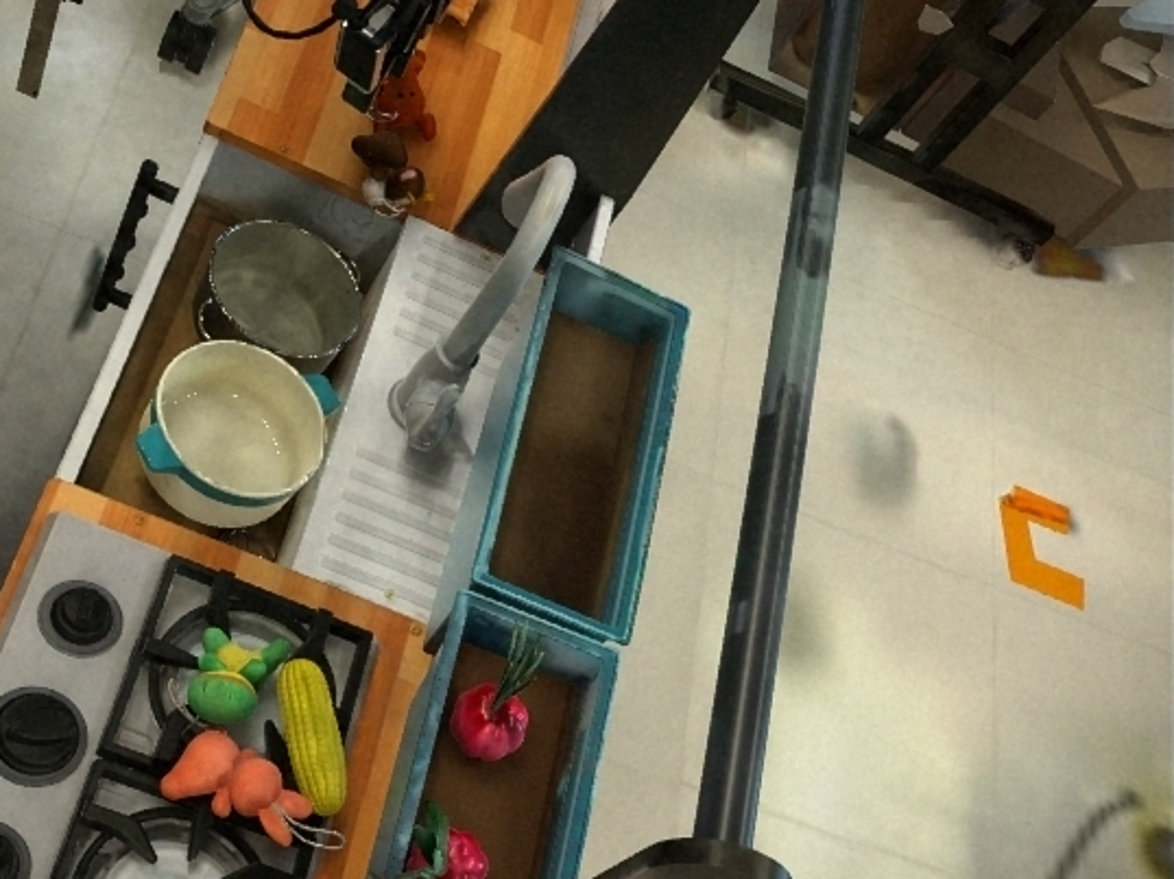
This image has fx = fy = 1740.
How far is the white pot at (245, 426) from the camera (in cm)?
127.0
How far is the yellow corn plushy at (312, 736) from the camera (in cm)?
101.1
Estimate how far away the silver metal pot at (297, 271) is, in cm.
130.5
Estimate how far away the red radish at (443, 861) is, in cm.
89.3
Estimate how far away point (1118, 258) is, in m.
2.578
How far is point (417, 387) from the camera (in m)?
1.181
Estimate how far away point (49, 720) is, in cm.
97.8
